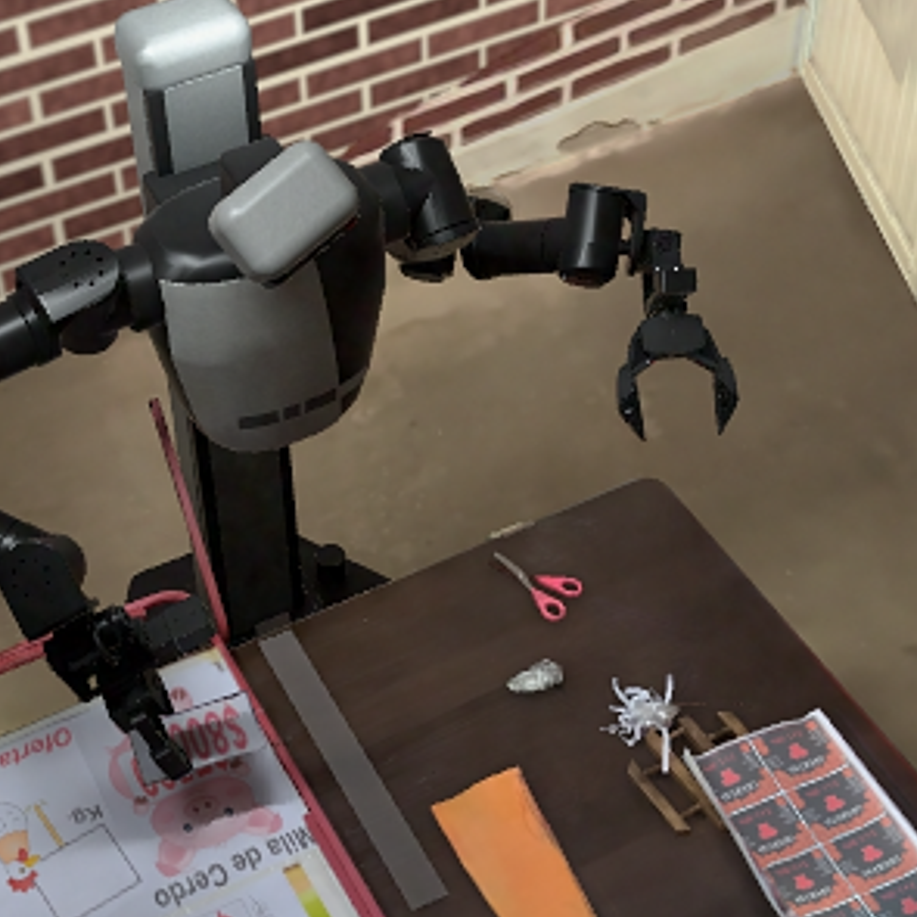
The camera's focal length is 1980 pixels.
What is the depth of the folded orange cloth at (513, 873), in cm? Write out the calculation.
Physical size ~ 11.1 cm
Edge pixels: (479, 891), (561, 848)
Size in pixels = sqrt((561 - 479)**2 + (891 - 848)**2) = 93 px
Depth = focal length * physical size / size in pixels = 1980 * 11.1 / 93 = 236.3 cm
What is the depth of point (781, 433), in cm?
384.7
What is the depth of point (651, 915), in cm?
227.4
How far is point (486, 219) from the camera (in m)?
2.745
